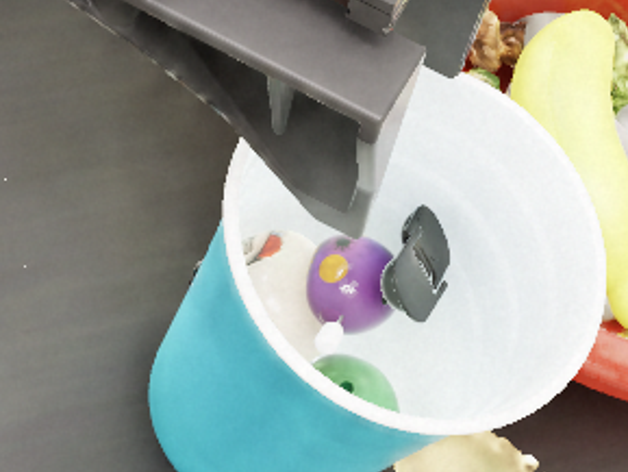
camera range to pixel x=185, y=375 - 64.6 centimeters.
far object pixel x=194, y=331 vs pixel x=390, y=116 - Pixel x=194, y=331.
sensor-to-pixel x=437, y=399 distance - 66.6 centimeters.
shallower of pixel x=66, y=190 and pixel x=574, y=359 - Pixel x=574, y=359.
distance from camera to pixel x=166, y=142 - 72.3 centimeters.
